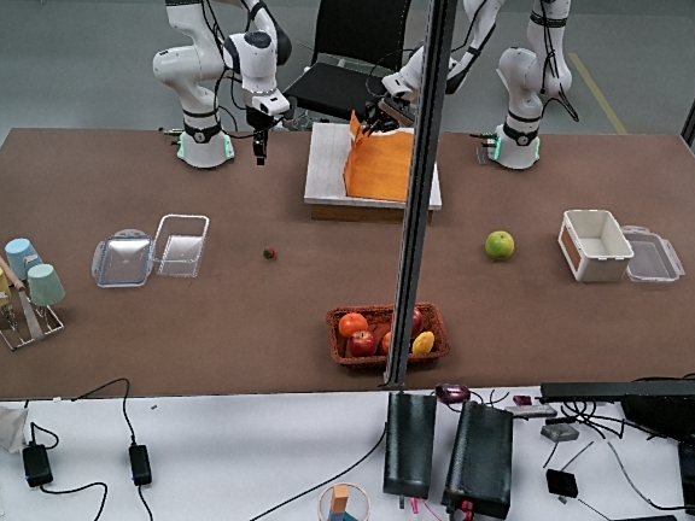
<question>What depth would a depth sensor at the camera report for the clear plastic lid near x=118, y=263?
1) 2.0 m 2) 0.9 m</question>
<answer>1</answer>
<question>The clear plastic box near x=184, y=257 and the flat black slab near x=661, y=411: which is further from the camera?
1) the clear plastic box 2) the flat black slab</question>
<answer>1</answer>
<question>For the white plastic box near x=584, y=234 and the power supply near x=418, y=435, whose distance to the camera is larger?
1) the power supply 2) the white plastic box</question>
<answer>2</answer>
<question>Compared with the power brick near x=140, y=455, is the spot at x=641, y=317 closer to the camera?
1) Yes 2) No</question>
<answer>2</answer>
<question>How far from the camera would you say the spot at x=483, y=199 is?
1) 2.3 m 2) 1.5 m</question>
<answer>1</answer>
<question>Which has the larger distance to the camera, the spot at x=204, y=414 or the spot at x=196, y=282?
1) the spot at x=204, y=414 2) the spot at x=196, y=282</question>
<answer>2</answer>
